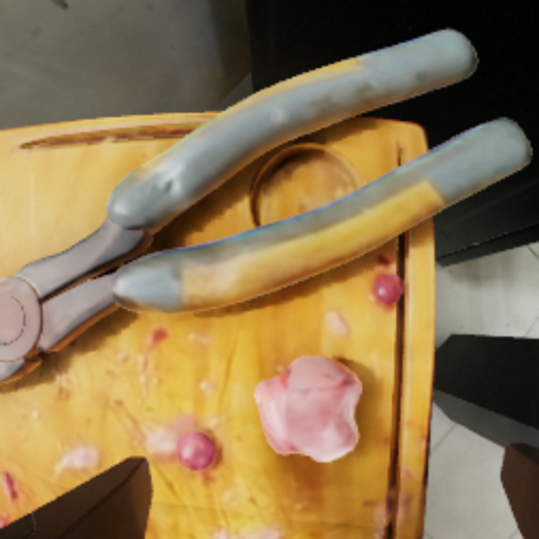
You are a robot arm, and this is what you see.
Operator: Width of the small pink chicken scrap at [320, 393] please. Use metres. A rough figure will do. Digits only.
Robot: 0.03
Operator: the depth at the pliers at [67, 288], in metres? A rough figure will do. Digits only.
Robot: 0.13
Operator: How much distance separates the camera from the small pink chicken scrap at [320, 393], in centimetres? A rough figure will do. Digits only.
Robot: 13
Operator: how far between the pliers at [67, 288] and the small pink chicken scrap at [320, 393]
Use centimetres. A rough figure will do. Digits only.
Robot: 8
